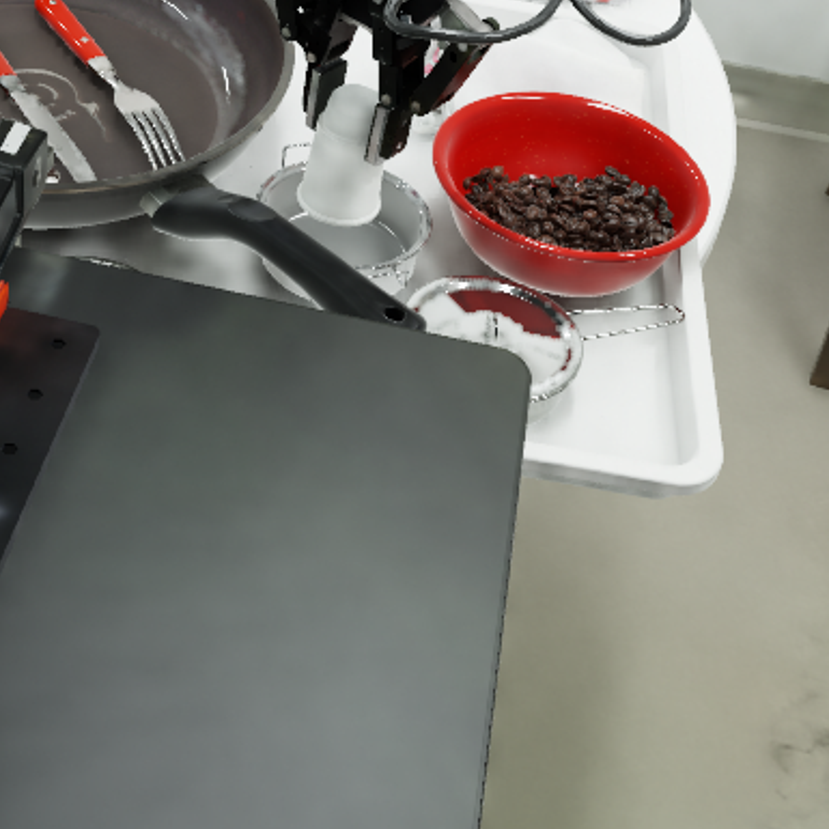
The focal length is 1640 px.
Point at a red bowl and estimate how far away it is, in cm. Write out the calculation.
Location: (543, 138)
Edge pixels: (433, 150), (692, 237)
Span in pixels = sqrt((692 - 433)^2 + (237 - 150)^2) = 273 px
Real span: about 15.5 cm
Depth = focal length * real span / span in pixels = 1640 * 15.5 / 273 = 93.1 cm
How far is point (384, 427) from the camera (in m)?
0.553
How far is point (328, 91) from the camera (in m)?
0.861
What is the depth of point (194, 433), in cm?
53.8
